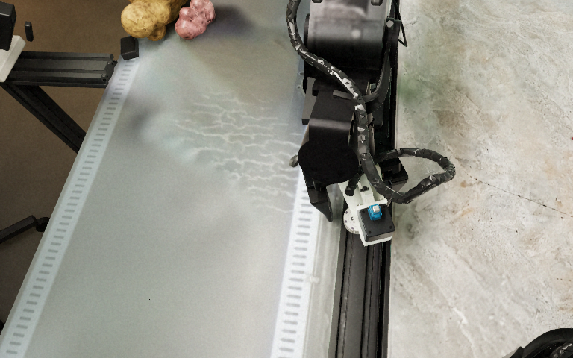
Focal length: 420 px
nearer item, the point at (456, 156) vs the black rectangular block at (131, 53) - the point at (456, 156)
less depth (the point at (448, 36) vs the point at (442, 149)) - the point at (442, 149)
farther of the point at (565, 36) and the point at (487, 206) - the point at (565, 36)
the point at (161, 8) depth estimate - 0.743 m
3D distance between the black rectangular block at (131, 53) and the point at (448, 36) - 0.573 m
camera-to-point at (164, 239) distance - 0.615 m
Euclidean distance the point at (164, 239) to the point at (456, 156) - 0.448 m
